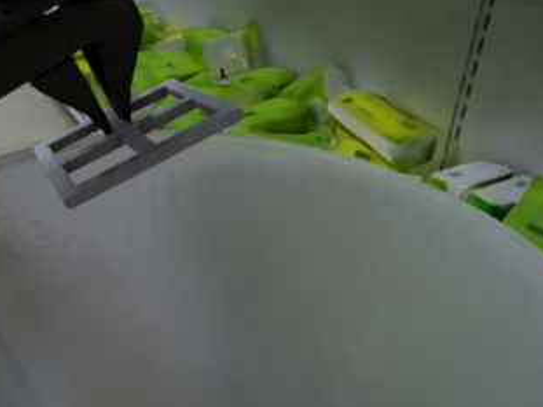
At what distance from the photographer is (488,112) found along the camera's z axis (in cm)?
73.7

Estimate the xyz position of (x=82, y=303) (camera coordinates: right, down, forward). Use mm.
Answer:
(-138, 73, 479)

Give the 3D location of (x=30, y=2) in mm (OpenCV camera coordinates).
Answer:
(-89, -75, 235)

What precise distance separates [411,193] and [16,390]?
0.983ft

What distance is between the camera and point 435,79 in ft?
2.564

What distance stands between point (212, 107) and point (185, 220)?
0.195 m

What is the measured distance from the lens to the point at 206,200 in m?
0.477

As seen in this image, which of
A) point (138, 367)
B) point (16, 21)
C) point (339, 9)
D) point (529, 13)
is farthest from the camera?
point (339, 9)

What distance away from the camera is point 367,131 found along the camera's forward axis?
74.7 centimetres

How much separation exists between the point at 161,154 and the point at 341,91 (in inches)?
24.33

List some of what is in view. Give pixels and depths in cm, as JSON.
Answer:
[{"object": "yellow packet", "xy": [388, 137], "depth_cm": 73.7}, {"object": "light grey plastic grid", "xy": [128, 137], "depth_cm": 30.2}]

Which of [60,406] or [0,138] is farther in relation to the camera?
[0,138]

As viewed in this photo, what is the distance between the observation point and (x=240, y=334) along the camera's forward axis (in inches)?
20.68

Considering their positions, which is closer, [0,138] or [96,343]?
[96,343]

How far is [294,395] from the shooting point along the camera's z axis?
53.6 cm

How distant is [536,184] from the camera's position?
0.634 meters

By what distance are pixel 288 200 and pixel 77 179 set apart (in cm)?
14.6

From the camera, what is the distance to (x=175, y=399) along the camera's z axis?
55.1 centimetres
